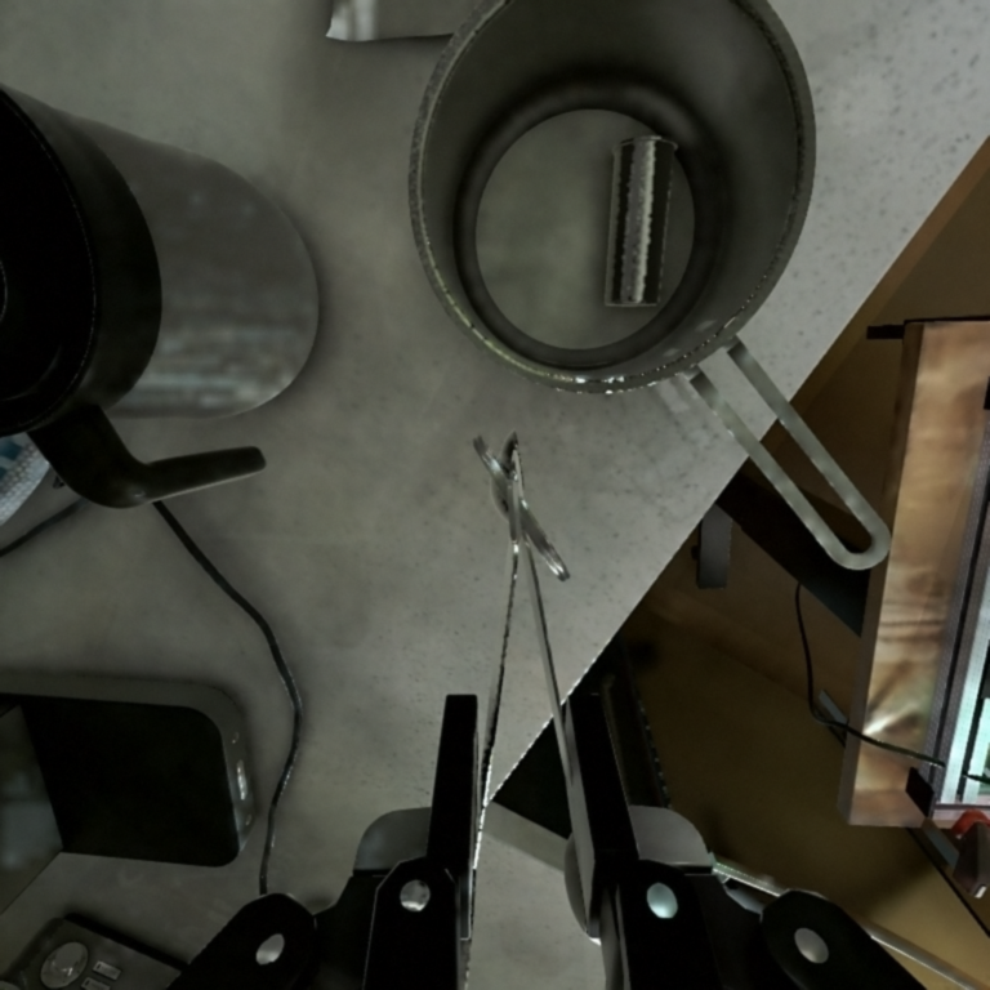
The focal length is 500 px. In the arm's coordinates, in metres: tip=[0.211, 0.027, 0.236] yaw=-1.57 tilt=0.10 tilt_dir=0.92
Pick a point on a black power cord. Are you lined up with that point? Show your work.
Black power cord: pixel (270, 634)
Spot straight below the gripper: (532, 466)
Offset right in the image ~ -0.203 m
Offset up in the image ~ -0.134 m
Image right, in the arm's axes = (cos(yaw), sin(yaw)) = (cos(-1.57), sin(-1.57)) = (0.001, -1.000)
Image up, in the arm's axes = (-sin(yaw), cos(yaw)) = (1.000, 0.001)
Move = offset right * image right + offset up * image up = -0.203 * (0.001, -1.000) + (-0.134) * (1.000, 0.001) = (-0.134, 0.203) m
New position = tip + move = (0.211, 0.027) + (-0.134, 0.203) = (0.077, 0.230) m
Length of the move = sqrt((-0.134)**2 + 0.203**2) = 0.243 m
Lined up (within 0.02 m)? 0.243 >= 0.02, so no
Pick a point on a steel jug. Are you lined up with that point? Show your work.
Steel jug: pixel (248, 282)
Spot straight below the gripper: (532, 466)
Offset right in the image ~ -0.148 m
Offset up in the image ~ 0.115 m
Image right, in the arm's axes = (cos(yaw), sin(yaw)) = (cos(-1.57), sin(-1.57)) = (0.001, -1.000)
Image up, in the arm's axes = (-sin(yaw), cos(yaw)) = (1.000, 0.001)
Move = offset right * image right + offset up * image up = -0.148 * (0.001, -1.000) + 0.115 * (1.000, 0.001) = (0.115, 0.148) m
New position = tip + move = (0.211, 0.027) + (0.115, 0.148) = (0.326, 0.175) m
Length of the move = sqrt(0.115**2 + 0.148**2) = 0.187 m
Lined up (within 0.02 m)? 0.187 >= 0.02, so no
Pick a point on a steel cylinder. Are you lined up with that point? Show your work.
Steel cylinder: pixel (650, 181)
Spot straight below the gripper: (532, 466)
Offset right in the image ~ 0.060 m
Offset up in the image ~ 0.168 m
Image right, in the arm's axes = (cos(yaw), sin(yaw)) = (cos(-1.57), sin(-1.57)) = (0.001, -1.000)
Image up, in the arm's axes = (-sin(yaw), cos(yaw)) = (1.000, 0.001)
Move = offset right * image right + offset up * image up = 0.060 * (0.001, -1.000) + 0.168 * (1.000, 0.001) = (0.168, -0.060) m
New position = tip + move = (0.211, 0.027) + (0.168, -0.060) = (0.379, -0.033) m
Length of the move = sqrt(0.168**2 + (-0.060)**2) = 0.178 m
Lined up (within 0.02 m)? 0.178 >= 0.02, so no
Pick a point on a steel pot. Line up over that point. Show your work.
Steel pot: pixel (490, 154)
Spot straight below the gripper: (532, 466)
Offset right in the image ~ -0.029 m
Offset up in the image ~ 0.193 m
Image right, in the arm's axes = (cos(yaw), sin(yaw)) = (cos(-1.57), sin(-1.57)) = (0.001, -1.000)
Image up, in the arm's axes = (-sin(yaw), cos(yaw)) = (1.000, 0.001)
Move = offset right * image right + offset up * image up = -0.029 * (0.001, -1.000) + 0.193 * (1.000, 0.001) = (0.193, 0.029) m
New position = tip + move = (0.211, 0.027) + (0.193, 0.029) = (0.404, 0.056) m
Length of the move = sqrt(0.193**2 + 0.029**2) = 0.195 m
Lined up to begin with (within 0.02 m)? 0.195 >= 0.02, so no
